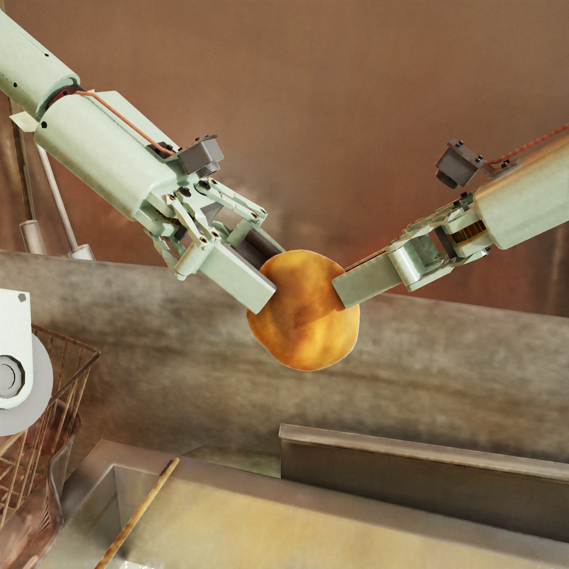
**Measure the brown wire basket at <53, 334> to the long wooden stick at <105, 562>, straight line.
(1) 23.8cm
(2) 11.0cm
(3) 5.1cm
(4) 2.3cm**
1

**Camera distance of the long wooden stick at <105, 562>?
(1) 83.1cm
(2) 136.4cm
(3) 223.9cm
(4) 50.6cm**
1

**Distance of the spot at <272, 286> from the lens?
(1) 61.0cm
(2) 40.9cm
(3) 27.4cm
(4) 91.0cm**
1

**What's the z-distance of the brown wire basket at <53, 334> from the camera?
(1) 90.8cm
(2) 37.9cm
(3) 24.5cm
(4) 58.7cm**
1

**Is distance camera to the spot at <456, 109> smaller than 40cm?
(1) Yes
(2) No**
2

**Work out how far the spot at <249, 397> is from the camera's viewpoint.
(1) 206.3cm
(2) 97.4cm**
2

**depth from camera for the spot at <398, 144>
(1) 152.3cm
(2) 95.8cm**
2

